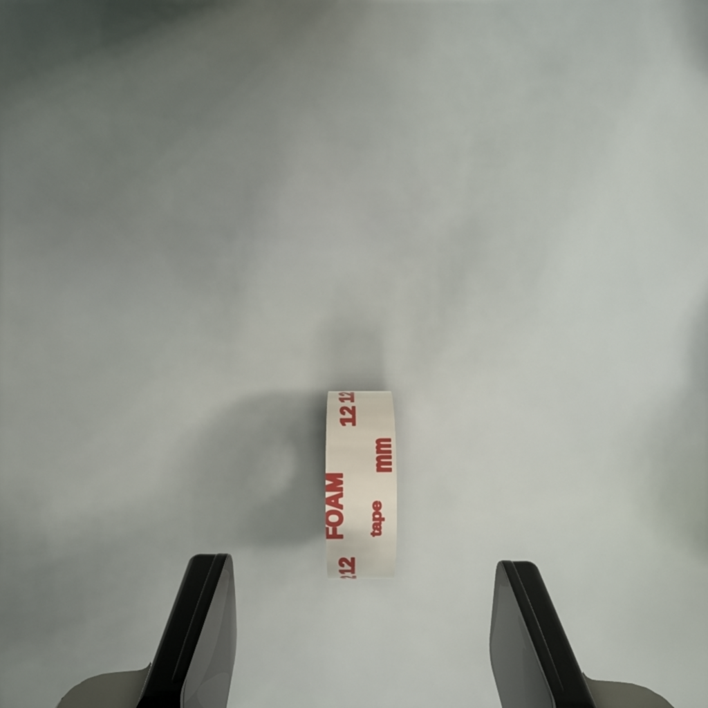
Looking at this photo, would you say the surface at x=682, y=624 is nearer to the camera than the white tape roll at x=357, y=476? Reply YES or NO. -> NO.
Next, the distance between the surface at x=29, y=131 and the white tape roll at x=357, y=476. -> 11.7 cm.
Please estimate how far the surface at x=538, y=451 lies from the surface at x=303, y=461. -> 6.7 cm.
Find the depth of the surface at x=29, y=131. -> 18.1 cm.
What depth does the camera see the surface at x=266, y=553 at? -> 21.7 cm.
The surface at x=303, y=461 — depth? -> 20.8 cm.
In three-dimensional space, how far apart are the surface at x=200, y=444 and the surface at x=352, y=43? -> 11.3 cm.
